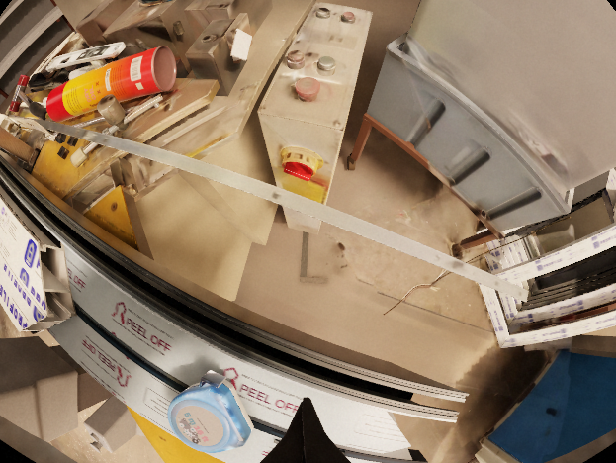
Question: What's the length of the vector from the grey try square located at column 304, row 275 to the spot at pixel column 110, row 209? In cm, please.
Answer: 94.1

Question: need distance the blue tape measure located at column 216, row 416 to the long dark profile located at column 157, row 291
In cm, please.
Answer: 12.2

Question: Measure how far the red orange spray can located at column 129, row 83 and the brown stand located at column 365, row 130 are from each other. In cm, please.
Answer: 81.5

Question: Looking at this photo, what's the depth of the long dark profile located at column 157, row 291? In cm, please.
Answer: 20.8

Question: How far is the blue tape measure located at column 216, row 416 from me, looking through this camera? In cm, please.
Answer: 15.3

